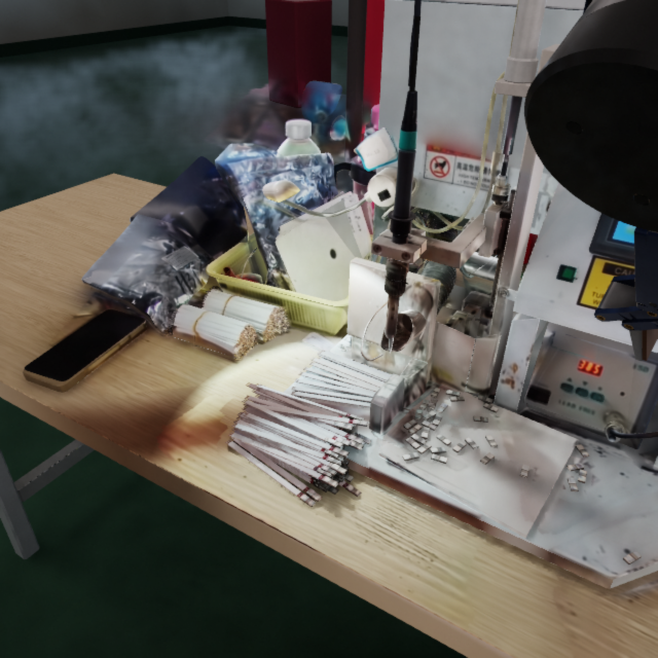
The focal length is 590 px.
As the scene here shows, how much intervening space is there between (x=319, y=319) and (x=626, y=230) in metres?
0.381

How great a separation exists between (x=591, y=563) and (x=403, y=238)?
1.036 feet

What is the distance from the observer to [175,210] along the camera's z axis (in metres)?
0.963

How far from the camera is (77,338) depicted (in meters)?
0.770

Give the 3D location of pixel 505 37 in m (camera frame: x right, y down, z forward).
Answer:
(0.169, -0.280, 0.570)

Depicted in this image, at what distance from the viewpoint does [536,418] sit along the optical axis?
0.643 meters

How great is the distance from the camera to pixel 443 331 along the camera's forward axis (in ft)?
2.128

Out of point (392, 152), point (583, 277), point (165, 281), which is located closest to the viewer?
point (583, 277)

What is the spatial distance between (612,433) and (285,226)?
454mm

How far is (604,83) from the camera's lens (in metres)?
0.134

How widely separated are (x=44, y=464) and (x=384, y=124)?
3.640ft

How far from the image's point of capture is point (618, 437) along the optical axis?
549 millimetres

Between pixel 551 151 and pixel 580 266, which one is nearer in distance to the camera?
pixel 551 151

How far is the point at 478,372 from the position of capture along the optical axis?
0.651 metres

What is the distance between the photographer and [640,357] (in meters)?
0.435

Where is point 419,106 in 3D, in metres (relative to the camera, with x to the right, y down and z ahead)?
(0.099, -0.243, 0.647)
